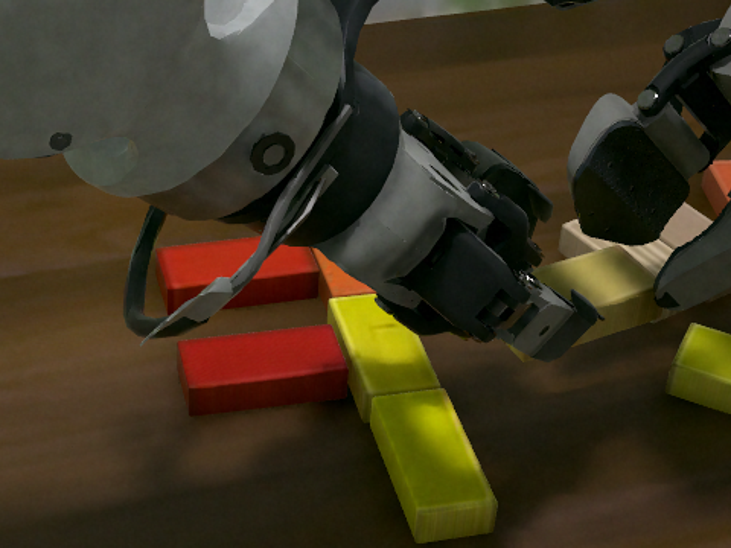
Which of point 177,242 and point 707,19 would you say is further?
point 707,19

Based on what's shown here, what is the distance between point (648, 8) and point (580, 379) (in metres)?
0.331

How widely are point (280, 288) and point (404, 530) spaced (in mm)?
133

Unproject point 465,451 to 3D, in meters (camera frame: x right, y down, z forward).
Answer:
(0.035, 0.062, 0.552)

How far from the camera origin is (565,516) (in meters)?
0.549

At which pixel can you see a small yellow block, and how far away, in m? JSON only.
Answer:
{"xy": [721, 355], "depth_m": 0.604}

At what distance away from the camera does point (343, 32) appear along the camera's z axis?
427mm

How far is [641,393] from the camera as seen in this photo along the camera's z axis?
60.6 centimetres

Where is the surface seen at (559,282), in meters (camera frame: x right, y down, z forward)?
(0.068, 0.003, 0.553)

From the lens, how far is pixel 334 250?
445 mm

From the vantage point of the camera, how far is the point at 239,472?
0.556 meters

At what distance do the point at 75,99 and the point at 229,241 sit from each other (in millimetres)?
300

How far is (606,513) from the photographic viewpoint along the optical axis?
552mm

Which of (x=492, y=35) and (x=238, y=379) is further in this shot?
(x=492, y=35)

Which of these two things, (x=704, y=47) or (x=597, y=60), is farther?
(x=597, y=60)

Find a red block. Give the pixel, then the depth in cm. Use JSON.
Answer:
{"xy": [226, 382], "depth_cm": 57.3}

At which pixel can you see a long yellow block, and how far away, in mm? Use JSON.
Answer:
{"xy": [428, 439], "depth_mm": 555}

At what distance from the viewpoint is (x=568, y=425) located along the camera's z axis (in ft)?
1.930

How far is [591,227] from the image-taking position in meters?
0.576

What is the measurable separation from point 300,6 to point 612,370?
0.265 m
